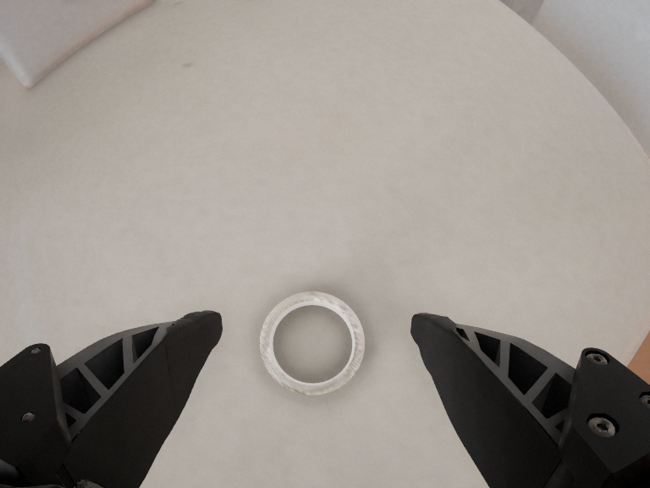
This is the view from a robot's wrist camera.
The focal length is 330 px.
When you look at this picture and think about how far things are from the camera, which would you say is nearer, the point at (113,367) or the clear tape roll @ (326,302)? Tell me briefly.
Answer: The point at (113,367), I think.
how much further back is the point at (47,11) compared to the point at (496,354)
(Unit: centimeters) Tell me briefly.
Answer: My estimate is 9.5 cm.
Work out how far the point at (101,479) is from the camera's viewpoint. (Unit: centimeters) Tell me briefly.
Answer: 4.1 cm or so.
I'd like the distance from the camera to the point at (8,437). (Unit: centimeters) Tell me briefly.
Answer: Around 2.6 cm.
